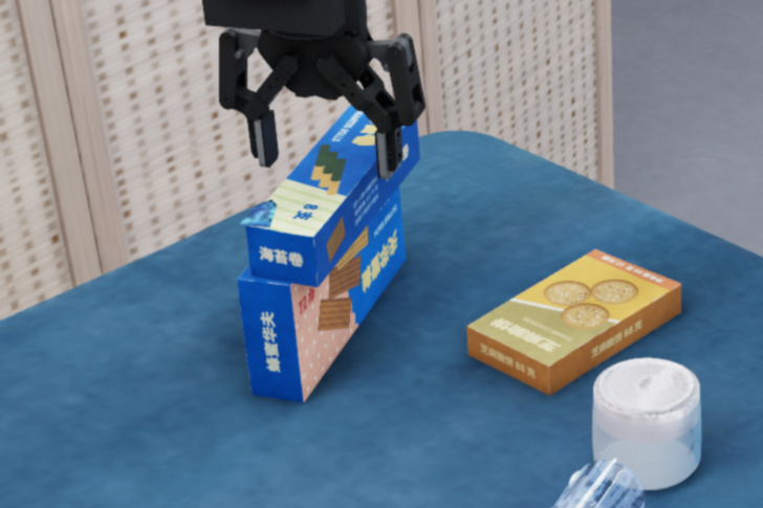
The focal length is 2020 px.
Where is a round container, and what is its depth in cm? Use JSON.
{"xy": [663, 388], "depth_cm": 134.5}
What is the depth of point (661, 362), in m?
1.368
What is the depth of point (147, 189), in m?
2.200
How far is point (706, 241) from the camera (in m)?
1.628
